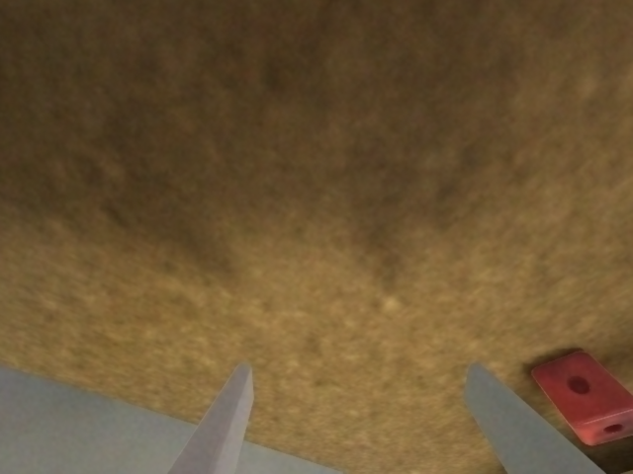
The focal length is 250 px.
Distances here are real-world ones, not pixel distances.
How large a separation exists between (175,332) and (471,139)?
17.8 centimetres

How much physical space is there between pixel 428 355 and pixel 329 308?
0.244 feet

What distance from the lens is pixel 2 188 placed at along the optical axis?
10.6 cm

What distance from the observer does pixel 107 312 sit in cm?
14.1

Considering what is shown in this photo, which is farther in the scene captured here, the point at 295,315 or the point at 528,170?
the point at 295,315

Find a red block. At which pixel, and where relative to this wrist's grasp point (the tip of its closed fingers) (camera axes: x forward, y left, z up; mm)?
(588, 411), offset (45, -131, -42)

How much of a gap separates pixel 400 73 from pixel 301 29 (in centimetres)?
3.5

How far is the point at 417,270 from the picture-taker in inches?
4.94

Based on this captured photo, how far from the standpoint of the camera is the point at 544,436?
61mm

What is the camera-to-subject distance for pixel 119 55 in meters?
0.083

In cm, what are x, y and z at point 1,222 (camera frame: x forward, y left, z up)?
(11.4, 14.2, 0.6)

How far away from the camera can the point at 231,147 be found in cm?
9.7

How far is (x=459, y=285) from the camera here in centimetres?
13.0

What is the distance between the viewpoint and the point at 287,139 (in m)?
0.096

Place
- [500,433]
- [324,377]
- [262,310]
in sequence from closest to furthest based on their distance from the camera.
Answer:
[500,433], [262,310], [324,377]

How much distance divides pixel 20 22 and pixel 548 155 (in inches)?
7.38

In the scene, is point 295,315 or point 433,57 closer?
point 433,57

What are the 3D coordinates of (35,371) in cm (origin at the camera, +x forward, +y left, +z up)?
(16.9, 18.9, -9.0)
